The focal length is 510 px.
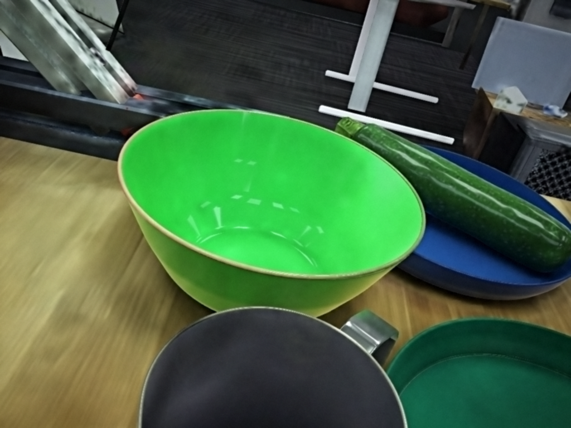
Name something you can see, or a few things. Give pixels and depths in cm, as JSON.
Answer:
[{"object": "bright green bowl", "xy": [224, 236], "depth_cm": 32.3}]

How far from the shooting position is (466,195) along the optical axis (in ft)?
1.187

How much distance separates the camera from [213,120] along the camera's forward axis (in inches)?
12.49

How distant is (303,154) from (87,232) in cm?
14.1

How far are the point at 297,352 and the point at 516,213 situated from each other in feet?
0.797

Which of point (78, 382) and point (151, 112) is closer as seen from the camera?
point (78, 382)

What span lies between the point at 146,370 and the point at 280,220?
137mm

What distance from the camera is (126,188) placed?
0.745 feet

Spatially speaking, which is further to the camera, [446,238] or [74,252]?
[446,238]

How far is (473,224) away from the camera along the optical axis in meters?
0.364

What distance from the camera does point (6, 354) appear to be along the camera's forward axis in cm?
22.4

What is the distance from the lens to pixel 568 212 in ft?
1.529

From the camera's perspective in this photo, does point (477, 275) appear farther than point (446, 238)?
No

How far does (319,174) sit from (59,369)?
18.7 centimetres

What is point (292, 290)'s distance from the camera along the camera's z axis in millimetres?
213

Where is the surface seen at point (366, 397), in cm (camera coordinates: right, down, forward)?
(2.5, 5.6, 15.7)

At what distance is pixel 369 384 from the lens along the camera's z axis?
0.507 ft

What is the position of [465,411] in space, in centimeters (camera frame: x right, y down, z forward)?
(8.7, 9.6, 24.9)
